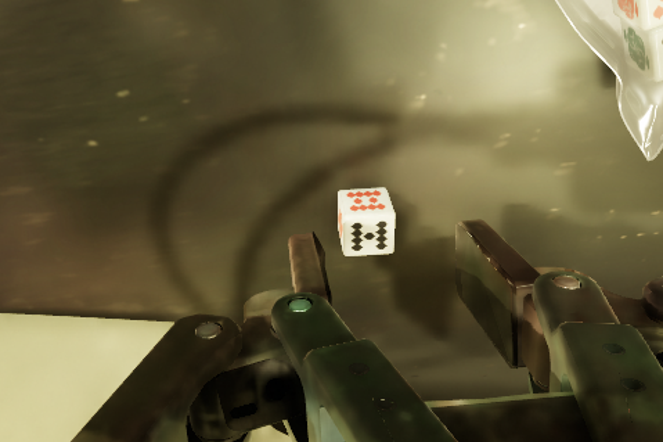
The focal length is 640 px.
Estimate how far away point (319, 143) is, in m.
0.197
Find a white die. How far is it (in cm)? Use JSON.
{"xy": [363, 205], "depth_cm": 19.5}
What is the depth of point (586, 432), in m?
0.089
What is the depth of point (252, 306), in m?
0.139
